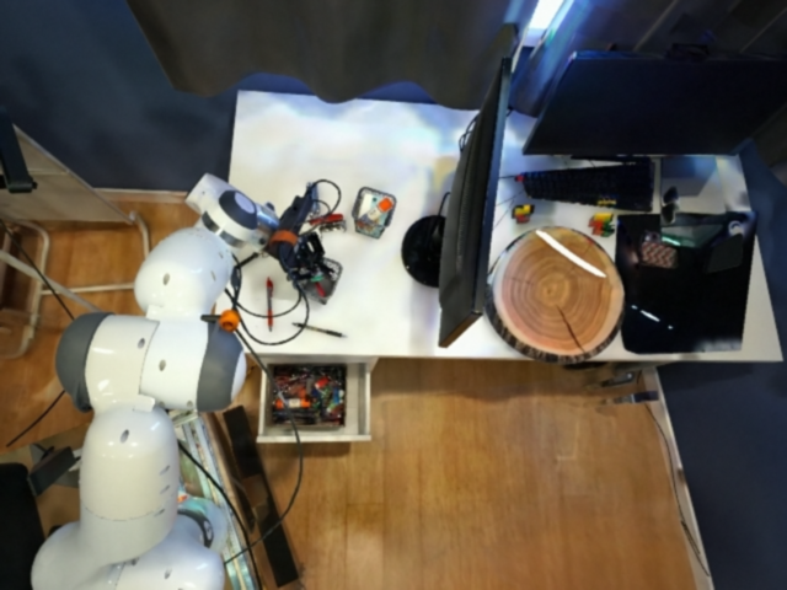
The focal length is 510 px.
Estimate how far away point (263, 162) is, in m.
1.380
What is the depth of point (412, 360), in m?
2.022
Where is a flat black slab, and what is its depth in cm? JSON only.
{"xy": [691, 309], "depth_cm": 140.6}
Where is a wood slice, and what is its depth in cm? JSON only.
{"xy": [560, 285], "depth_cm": 130.0}
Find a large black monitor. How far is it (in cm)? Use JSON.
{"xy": [670, 108], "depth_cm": 128.0}
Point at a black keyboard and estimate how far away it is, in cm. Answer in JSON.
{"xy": [603, 184], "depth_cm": 146.2}
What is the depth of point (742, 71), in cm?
116.5
